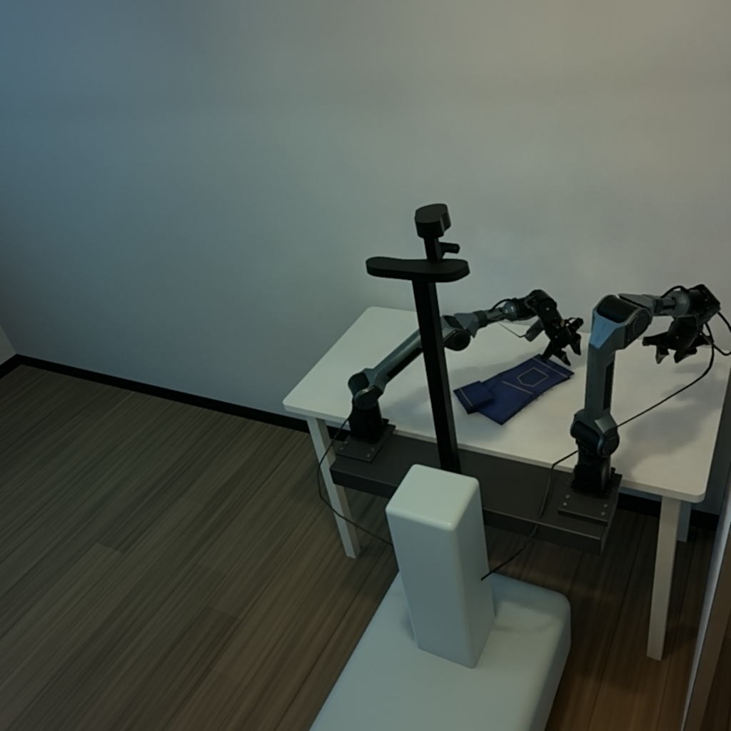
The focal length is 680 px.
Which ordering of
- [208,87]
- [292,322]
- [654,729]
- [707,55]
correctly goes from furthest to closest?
[292,322] → [208,87] → [654,729] → [707,55]

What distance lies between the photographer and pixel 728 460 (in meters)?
2.165

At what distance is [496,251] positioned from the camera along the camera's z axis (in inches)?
83.90

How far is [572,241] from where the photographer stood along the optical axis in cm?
198.8

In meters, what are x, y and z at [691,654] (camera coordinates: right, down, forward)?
(0.960, 0.853, 2.009)

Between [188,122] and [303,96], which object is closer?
[303,96]

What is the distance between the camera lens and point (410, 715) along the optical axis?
1676mm

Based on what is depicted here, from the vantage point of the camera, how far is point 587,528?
59.27 inches

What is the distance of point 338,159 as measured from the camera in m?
2.217

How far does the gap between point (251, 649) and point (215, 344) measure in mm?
1383

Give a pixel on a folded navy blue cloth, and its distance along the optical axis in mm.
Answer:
(529, 385), 1955 mm

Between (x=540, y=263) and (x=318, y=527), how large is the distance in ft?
4.366

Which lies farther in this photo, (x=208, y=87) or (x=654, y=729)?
(x=208, y=87)

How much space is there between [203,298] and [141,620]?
4.339 feet

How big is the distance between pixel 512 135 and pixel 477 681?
1.450m

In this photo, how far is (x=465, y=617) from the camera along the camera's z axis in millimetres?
1623

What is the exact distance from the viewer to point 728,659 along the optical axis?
6.488ft

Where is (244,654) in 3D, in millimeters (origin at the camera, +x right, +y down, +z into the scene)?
(-404, 963, 2275)
